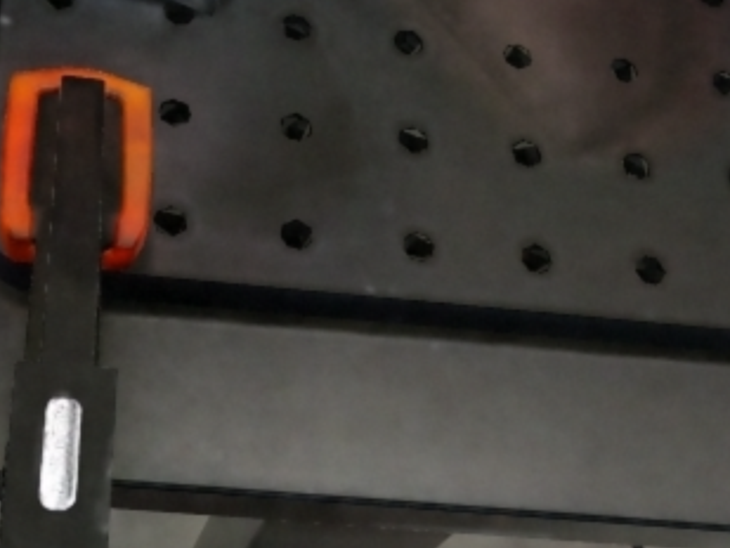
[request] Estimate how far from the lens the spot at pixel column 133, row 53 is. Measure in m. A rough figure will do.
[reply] Close to 0.29 m.
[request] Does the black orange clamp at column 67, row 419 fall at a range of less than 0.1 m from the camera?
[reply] No.
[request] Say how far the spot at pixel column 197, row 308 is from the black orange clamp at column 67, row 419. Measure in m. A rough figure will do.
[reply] It's about 0.07 m.
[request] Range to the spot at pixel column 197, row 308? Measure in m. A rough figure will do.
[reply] The spot at pixel column 197, row 308 sits about 0.28 m away.
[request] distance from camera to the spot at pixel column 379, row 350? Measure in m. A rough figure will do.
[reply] I'd estimate 0.29 m.
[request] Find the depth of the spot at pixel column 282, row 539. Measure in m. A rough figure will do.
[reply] It's about 0.57 m away.
